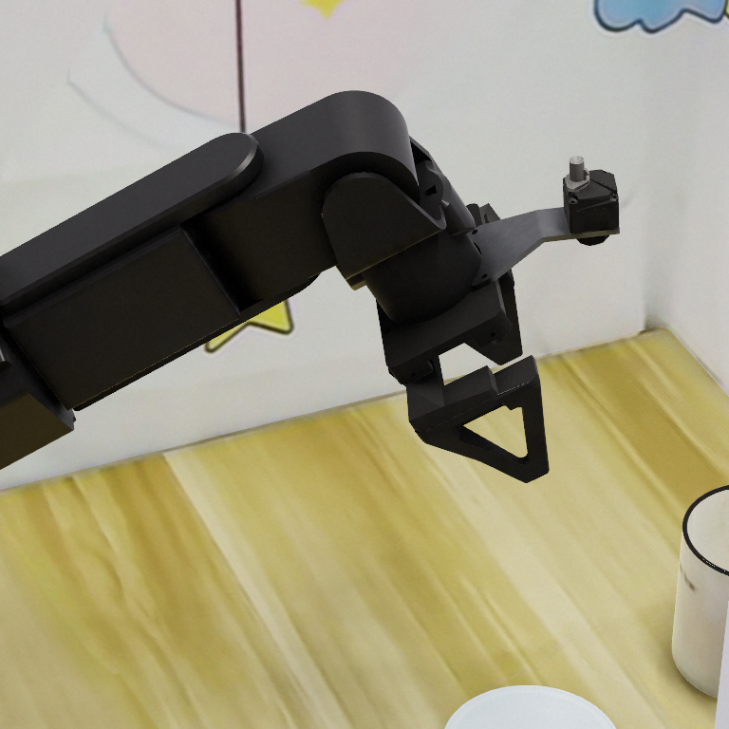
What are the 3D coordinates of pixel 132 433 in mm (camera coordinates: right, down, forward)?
(-143, 42, 1734)

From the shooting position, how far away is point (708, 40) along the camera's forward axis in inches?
68.42

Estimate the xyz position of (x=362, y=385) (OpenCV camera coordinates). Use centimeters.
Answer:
(-0.2, 1.4, 179.0)

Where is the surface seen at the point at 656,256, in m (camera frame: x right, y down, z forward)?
(0.190, -0.070, 1.831)

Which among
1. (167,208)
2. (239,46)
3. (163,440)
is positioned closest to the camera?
(167,208)

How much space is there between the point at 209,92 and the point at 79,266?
0.297m

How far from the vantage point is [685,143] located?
178.2 cm

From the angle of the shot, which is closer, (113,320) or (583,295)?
(113,320)

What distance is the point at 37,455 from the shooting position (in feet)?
5.627

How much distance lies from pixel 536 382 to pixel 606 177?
0.111 metres

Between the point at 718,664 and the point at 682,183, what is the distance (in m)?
0.375

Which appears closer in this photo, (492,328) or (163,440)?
(492,328)

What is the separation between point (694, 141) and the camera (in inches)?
69.94

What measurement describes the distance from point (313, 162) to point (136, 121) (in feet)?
0.972

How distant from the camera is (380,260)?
4.524 ft

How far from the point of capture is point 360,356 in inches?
69.99

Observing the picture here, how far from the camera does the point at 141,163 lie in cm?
164.3

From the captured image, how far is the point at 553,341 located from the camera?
183.4 cm

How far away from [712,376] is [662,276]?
7.4cm

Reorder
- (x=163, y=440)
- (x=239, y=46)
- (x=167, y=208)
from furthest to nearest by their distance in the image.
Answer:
(x=163, y=440), (x=239, y=46), (x=167, y=208)

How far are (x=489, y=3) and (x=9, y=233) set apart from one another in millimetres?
315

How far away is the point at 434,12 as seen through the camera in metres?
1.666

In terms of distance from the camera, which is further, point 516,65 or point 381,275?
point 516,65
